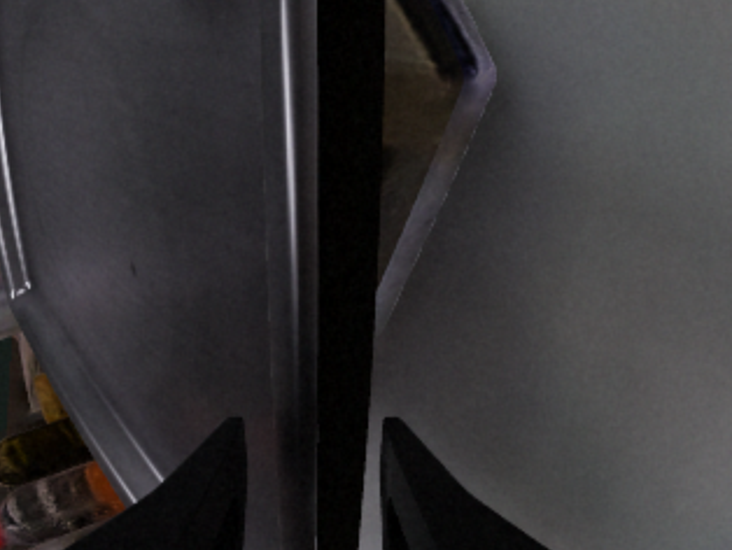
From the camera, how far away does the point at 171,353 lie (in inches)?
7.06

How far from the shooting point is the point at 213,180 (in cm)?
12.8

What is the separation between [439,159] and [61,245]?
183 mm

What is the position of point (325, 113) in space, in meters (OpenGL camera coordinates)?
(-0.006, 0.025, -0.095)

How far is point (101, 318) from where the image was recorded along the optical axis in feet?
0.776

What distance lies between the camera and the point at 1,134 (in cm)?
31.9

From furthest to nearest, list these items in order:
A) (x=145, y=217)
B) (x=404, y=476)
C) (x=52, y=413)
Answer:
(x=52, y=413), (x=145, y=217), (x=404, y=476)

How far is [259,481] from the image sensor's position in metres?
0.155

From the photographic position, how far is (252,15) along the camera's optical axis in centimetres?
10.0

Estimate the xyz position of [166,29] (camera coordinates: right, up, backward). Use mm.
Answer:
(-44, 55, -126)

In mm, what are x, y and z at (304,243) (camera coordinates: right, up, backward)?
(-8, 4, -79)

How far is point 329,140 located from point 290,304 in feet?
0.096

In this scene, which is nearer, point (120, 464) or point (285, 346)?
point (285, 346)

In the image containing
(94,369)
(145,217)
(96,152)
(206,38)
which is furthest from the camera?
(94,369)

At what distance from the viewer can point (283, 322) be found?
86 mm

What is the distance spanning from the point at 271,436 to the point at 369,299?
47 mm

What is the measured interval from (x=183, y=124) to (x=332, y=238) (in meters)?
0.052

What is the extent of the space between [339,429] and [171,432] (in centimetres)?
10.2

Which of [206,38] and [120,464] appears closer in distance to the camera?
[206,38]

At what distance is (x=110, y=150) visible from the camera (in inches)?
6.86

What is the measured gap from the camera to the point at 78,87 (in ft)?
0.608

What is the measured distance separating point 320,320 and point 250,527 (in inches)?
3.67
